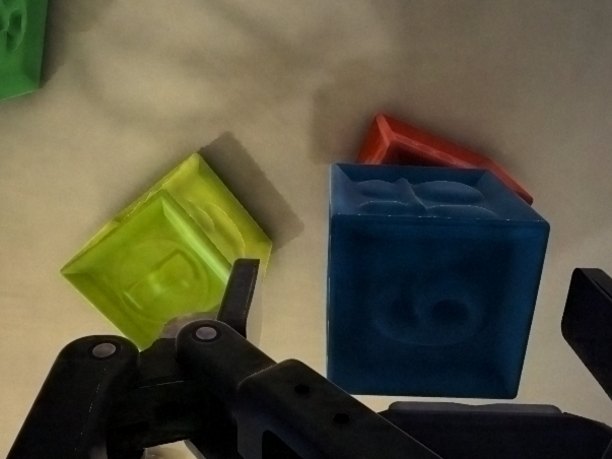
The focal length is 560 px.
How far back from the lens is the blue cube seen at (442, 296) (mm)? 148 millimeters
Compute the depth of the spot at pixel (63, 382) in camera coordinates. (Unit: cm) 9.6 centimeters
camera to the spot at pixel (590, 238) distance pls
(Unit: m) 0.255 meters
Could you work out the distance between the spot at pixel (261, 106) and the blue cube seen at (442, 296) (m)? 0.128 meters
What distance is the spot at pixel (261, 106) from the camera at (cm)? 24.0 centimeters
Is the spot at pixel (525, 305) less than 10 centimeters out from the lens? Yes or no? no
